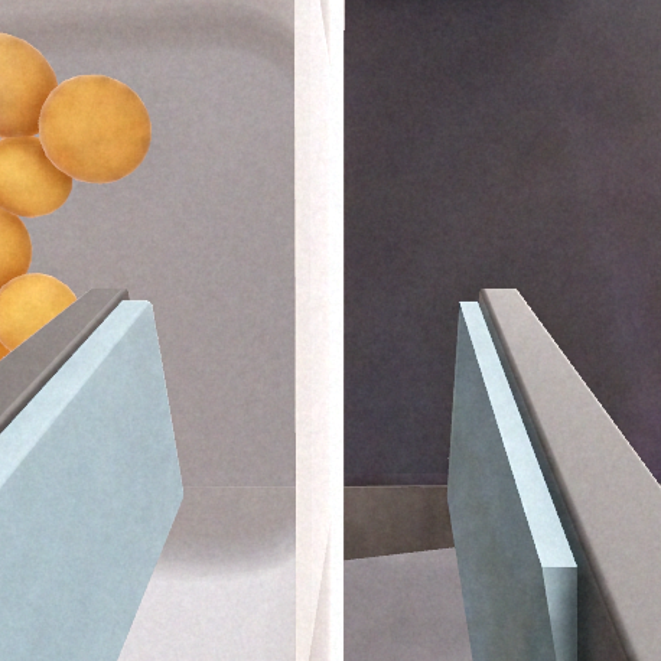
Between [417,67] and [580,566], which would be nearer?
[580,566]

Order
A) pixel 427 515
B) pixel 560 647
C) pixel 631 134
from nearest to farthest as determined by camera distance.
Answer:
pixel 560 647 → pixel 631 134 → pixel 427 515

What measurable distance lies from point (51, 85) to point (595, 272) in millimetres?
134

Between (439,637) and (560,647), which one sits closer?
(560,647)

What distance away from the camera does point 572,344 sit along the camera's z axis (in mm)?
145

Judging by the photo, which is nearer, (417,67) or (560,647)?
(560,647)

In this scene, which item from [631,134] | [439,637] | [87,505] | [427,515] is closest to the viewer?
[87,505]

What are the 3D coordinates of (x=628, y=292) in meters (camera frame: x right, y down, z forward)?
(0.070, -0.009, 0.141)

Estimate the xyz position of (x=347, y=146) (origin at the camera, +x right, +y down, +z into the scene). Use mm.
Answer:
(4, -46, 153)

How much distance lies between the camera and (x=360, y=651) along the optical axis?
0.918 feet

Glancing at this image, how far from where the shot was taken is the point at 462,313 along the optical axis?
67 millimetres

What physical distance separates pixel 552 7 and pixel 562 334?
7.7 centimetres

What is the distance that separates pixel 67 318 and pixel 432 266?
0.10 meters

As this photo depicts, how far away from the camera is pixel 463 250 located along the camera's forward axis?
14.9 cm

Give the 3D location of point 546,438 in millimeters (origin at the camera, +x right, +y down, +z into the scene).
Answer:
(16, 8, 44)

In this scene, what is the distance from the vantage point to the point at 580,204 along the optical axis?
0.467ft

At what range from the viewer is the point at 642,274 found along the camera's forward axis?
14.0cm

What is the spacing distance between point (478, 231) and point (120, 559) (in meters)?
0.11

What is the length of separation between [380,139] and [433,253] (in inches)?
1.22

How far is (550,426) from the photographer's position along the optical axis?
4.5cm

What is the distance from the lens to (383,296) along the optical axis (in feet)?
0.50

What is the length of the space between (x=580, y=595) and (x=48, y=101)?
147 millimetres

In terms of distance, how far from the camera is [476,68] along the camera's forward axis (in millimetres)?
146
